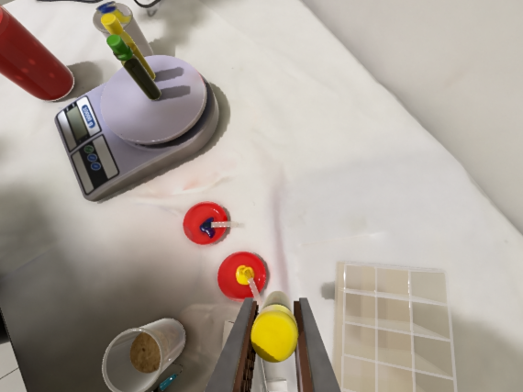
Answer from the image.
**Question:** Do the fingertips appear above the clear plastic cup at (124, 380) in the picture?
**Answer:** Yes.

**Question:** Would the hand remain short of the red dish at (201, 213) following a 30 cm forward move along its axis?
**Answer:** no

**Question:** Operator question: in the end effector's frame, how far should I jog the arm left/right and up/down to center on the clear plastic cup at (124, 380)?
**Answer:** You'd move 15.1 cm to the left and 11.9 cm down.

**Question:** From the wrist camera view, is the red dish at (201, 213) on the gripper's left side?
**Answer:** yes

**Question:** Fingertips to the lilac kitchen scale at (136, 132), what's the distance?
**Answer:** Close to 29.2 cm.

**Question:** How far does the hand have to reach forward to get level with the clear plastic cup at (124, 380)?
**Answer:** It's 6.1 cm.

